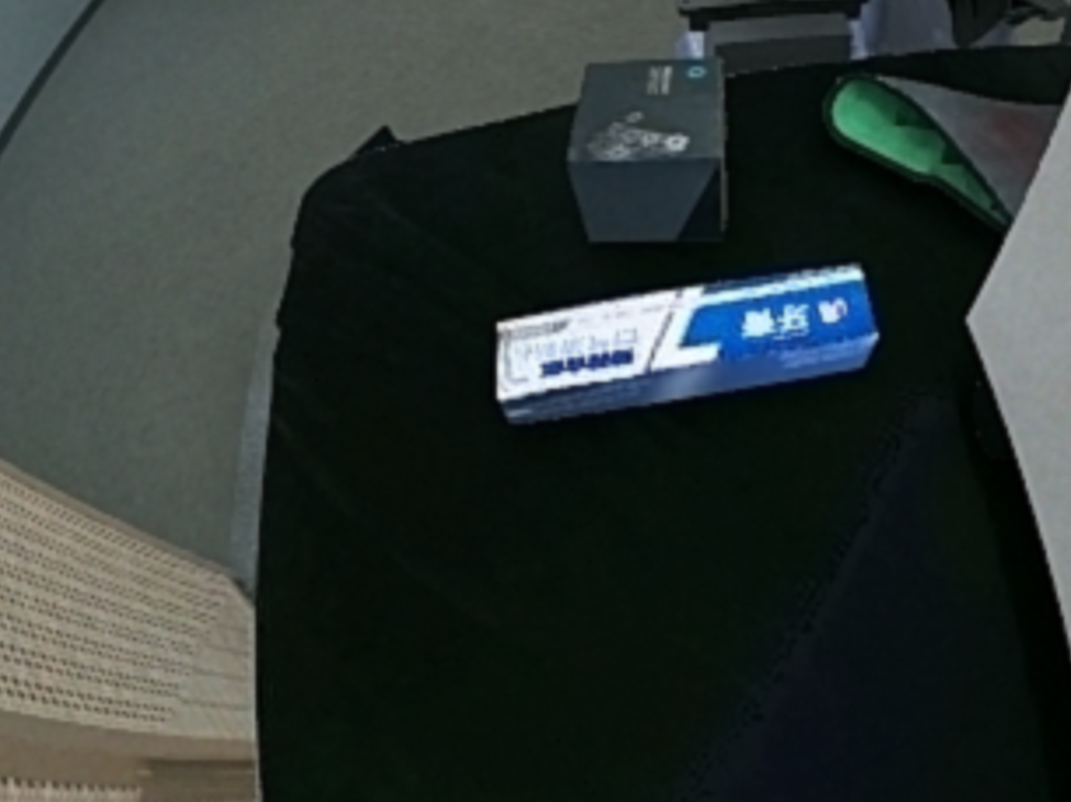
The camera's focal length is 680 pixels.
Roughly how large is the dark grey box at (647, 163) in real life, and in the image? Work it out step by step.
True size ≈ 13.5 cm
Endpoints: (647, 59), (647, 240)
Apparent size = 240 − 59 = 181 px
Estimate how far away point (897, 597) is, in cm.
35.0
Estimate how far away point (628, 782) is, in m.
0.32
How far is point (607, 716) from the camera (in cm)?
34.0
